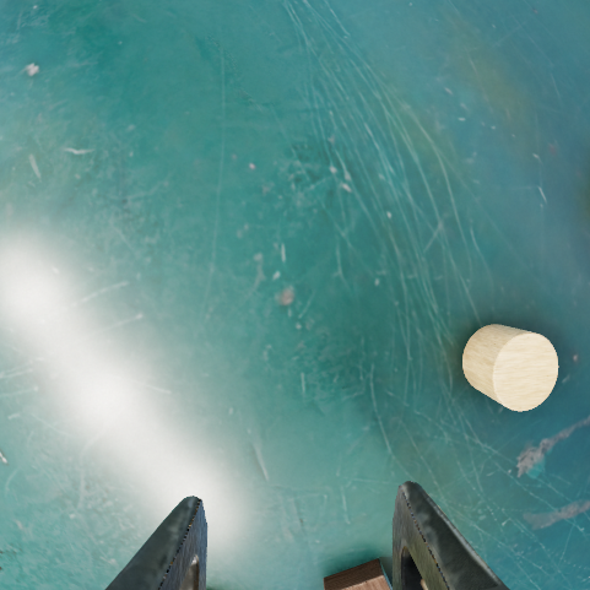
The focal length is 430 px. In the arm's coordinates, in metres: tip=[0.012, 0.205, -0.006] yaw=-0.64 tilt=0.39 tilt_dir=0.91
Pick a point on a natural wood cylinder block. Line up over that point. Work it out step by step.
Natural wood cylinder block: pixel (534, 362)
Going straight down, the gripper lands at: (293, 415)
Error right in the image ≈ 0.088 m
Error up in the image ≈ 0.023 m
Image right, in the arm's axes = (cos(yaw), sin(yaw)) = (cos(-0.64), sin(-0.64)) = (0.802, -0.597)
Image up, in the arm's axes = (-sin(yaw), cos(yaw)) = (0.597, 0.802)
Move = error right × image right + error up × image up = 0.088 × (0.802, -0.597) + 0.023 × (0.597, 0.802) = (0.084, -0.034) m
Goal = tip + move = (0.012, 0.205) + (0.084, -0.034) = (0.096, 0.171) m
Length of the move = √(0.084² + (-0.034)²) = 0.091 m
Already lined up (within 0.02 m)? 0.091 ≥ 0.02, so no
